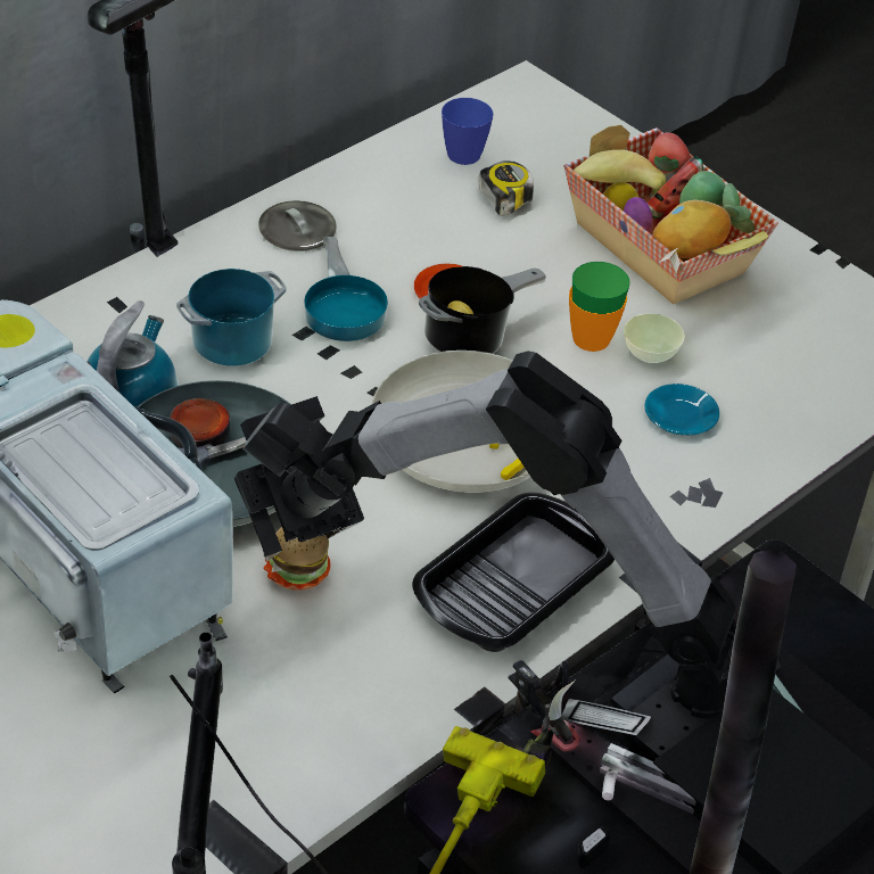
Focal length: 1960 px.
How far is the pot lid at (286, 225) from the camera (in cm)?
281.4
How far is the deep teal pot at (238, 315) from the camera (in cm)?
272.0
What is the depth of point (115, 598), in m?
2.111
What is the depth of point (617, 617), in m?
2.333
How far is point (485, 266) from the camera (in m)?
2.790
